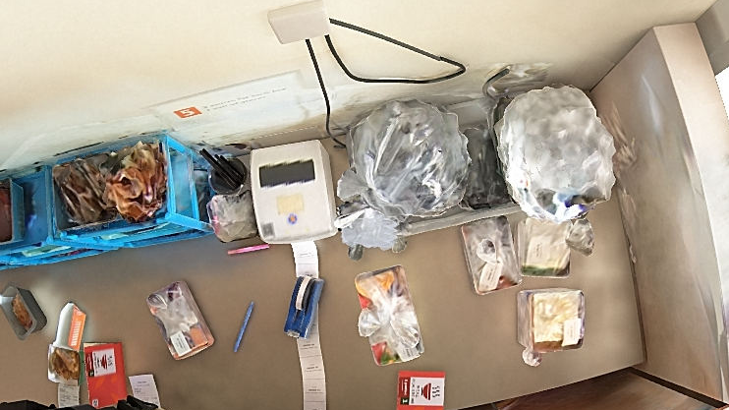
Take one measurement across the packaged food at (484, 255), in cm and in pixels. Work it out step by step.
Physical size: about 11.7 cm
Edges: (466, 260), (514, 249)
Size in the image = sqrt((514 - 466)^2 + (260 - 249)^2) = 49 px
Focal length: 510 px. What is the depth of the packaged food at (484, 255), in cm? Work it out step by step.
Depth = focal length * physical size / size in the image = 510 * 11.7 / 49 = 121.8 cm
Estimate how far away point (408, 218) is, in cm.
118.0
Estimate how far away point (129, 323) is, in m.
1.332
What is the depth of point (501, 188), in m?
1.155
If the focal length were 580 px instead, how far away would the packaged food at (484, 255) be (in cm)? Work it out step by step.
Depth = focal length * physical size / size in the image = 580 * 11.7 / 49 = 138.5 cm
